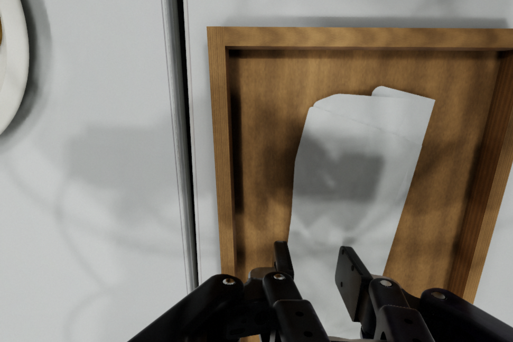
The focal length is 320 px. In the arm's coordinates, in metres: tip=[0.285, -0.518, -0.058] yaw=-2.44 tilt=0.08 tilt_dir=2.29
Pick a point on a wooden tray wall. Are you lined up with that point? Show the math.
Wooden tray wall: pixel (485, 189)
Spot straight below the gripper: (304, 236)
Error right in the picture: about 0.098 m
Error up in the picture: about 0.042 m
Picture right, in the arm's axes = (cos(yaw), sin(yaw)) = (cos(-2.44), sin(-2.44)) = (-0.764, -0.645)
Picture up, in the arm's axes = (-sin(yaw), cos(yaw)) = (0.645, -0.764)
Move = error right * picture right + error up * picture up = 0.098 * (-0.764, -0.645) + 0.042 * (0.645, -0.764) = (-0.048, -0.095) m
Goal = tip + move = (0.285, -0.518) + (-0.048, -0.095) = (0.237, -0.613) m
Length of the move = sqrt((-0.048)^2 + (-0.095)^2) = 0.106 m
Lined up (within 0.02 m)? 0.106 >= 0.02, so no
